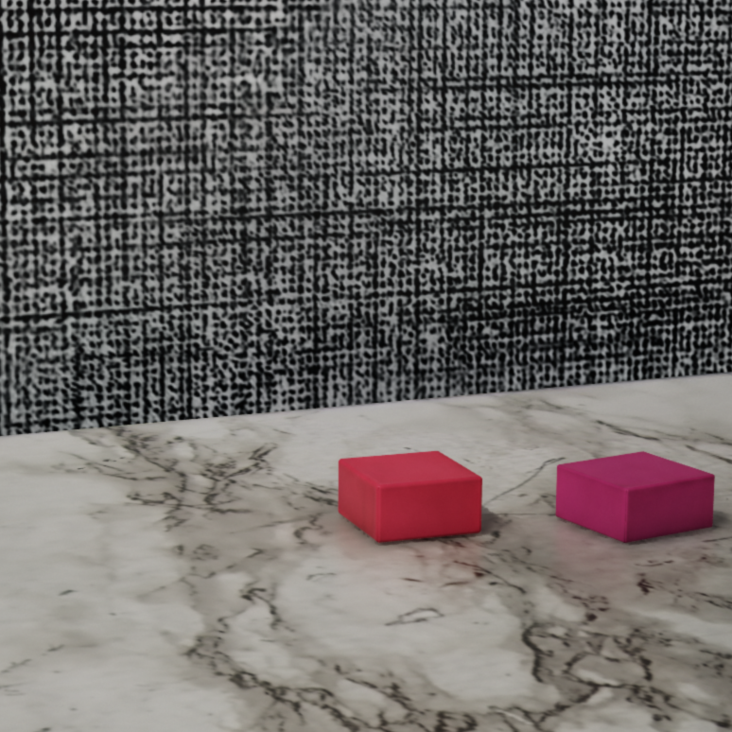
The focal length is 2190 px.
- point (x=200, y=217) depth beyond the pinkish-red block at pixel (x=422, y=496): 20.4 cm.
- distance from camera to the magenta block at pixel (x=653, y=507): 56.7 cm.
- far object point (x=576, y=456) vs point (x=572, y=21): Point (x=572, y=21).
